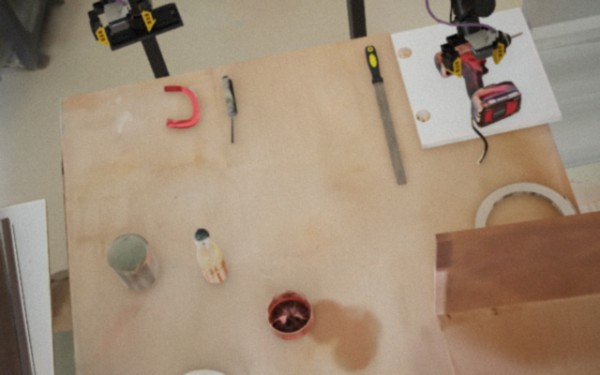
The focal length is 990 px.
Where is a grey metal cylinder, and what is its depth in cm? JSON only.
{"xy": [138, 277], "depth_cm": 228.8}
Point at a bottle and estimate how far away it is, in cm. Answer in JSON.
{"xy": [210, 252], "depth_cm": 221.4}
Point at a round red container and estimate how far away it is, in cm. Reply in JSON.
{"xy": [283, 322], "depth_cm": 226.0}
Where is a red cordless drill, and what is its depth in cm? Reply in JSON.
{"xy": [509, 97], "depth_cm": 239.2}
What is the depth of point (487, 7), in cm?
226.9
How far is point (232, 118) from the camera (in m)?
2.56
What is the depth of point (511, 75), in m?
2.52
